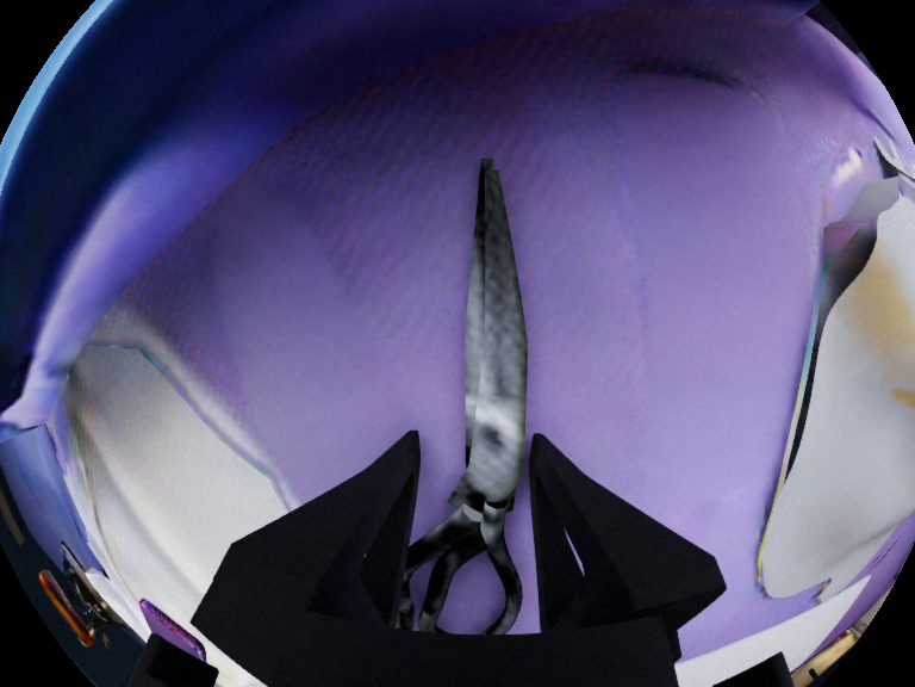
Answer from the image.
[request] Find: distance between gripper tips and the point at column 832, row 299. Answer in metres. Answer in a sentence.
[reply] The straight-line distance between the gripper tips and the point at column 832, row 299 is 0.181 m.
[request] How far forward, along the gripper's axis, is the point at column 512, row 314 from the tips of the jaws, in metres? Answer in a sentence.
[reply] The forward offset of the point at column 512, row 314 from the gripper's fingertips along the approach axis is 0.008 m.
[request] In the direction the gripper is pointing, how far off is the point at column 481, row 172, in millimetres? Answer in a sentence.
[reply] Moving straight along its axis, the tool tip reaches the level of the point at column 481, row 172 after 24 mm.
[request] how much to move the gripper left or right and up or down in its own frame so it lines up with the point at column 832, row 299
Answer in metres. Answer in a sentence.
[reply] It's 0.170 m right and 0.060 m up in the gripper's frame.
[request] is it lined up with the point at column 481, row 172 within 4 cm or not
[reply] no
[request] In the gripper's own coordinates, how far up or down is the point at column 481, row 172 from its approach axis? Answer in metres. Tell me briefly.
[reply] You'd move 0.087 m up.
